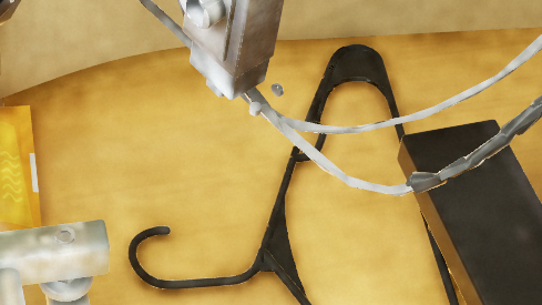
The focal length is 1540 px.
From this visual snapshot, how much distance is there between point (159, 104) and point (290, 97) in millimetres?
108

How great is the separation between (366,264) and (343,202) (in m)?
0.06

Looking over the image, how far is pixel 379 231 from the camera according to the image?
116.3cm

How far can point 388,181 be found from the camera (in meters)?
1.20

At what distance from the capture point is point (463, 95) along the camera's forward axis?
27.45 inches

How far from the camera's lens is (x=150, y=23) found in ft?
3.99

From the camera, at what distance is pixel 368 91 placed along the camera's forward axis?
1.26m

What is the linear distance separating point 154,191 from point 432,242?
0.697 ft

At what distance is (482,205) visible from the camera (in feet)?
3.39

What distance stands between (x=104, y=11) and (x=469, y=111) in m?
0.31

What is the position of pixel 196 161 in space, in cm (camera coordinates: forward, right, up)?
(119.2, -5.8, -0.7)

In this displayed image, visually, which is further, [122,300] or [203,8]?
[122,300]

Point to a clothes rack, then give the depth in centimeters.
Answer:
(65, 285), 100.9 centimeters

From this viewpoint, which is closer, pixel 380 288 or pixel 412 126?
pixel 380 288

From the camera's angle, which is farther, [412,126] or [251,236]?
[412,126]

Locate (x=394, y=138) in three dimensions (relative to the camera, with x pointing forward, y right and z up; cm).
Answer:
(122.9, 9.7, 1.1)

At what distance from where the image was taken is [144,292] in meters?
1.10

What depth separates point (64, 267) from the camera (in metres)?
0.99
